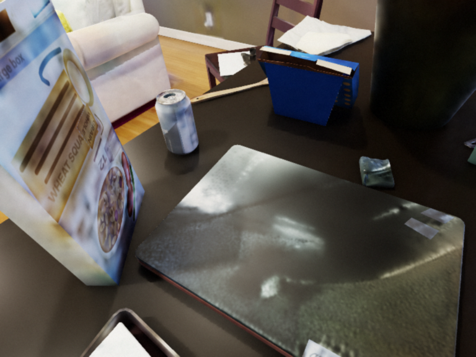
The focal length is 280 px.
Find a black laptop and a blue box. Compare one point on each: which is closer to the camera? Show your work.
Black laptop: at (362, 257), depth ≈ 36.4 cm
Blue box: at (295, 81), depth ≈ 57.1 cm
Depths: 36.4 < 57.1
Answer: black laptop
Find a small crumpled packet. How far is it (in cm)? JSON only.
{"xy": [369, 170], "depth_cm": 49.0}
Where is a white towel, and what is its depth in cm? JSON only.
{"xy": [298, 39], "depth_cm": 93.9}
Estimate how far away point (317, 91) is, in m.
0.562
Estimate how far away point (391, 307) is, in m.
0.319
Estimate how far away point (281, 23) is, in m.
1.653
